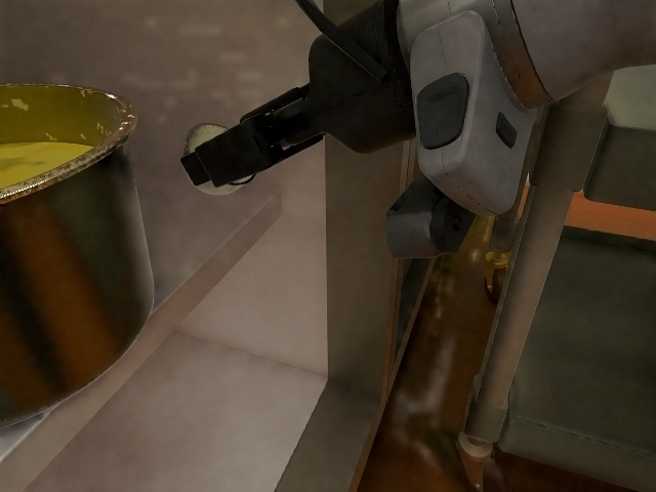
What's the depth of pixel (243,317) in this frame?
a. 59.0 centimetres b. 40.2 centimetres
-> a. 59.0 centimetres
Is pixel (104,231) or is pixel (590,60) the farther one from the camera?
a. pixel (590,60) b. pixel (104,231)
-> b. pixel (104,231)
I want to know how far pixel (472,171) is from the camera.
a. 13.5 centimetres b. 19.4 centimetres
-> b. 19.4 centimetres
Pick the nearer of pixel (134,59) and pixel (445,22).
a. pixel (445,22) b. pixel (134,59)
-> a. pixel (445,22)
